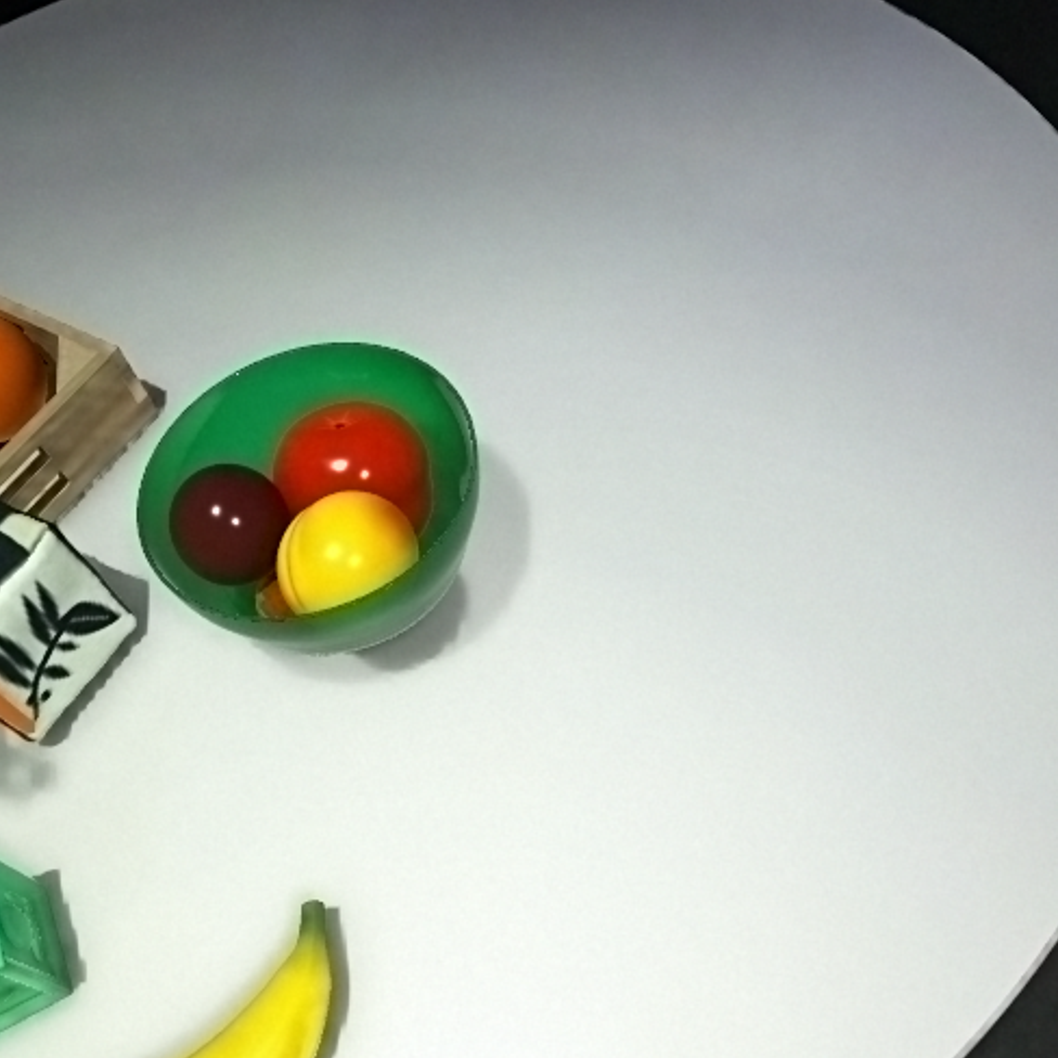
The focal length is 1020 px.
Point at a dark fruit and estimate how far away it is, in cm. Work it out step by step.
Position in the image: (222, 510)
Edge pixels: (208, 580), (247, 466)
Size in pixels = √((247 − 208)² + (580 − 466)²) = 120 px
Actual size ≈ 5.3 cm
Distance from the camera = focal length × actual size / size in pixels = 1020 × 5.3 / 120 = 45.0 cm
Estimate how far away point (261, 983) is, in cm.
42.2
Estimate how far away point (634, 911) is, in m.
0.41
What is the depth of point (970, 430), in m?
0.50
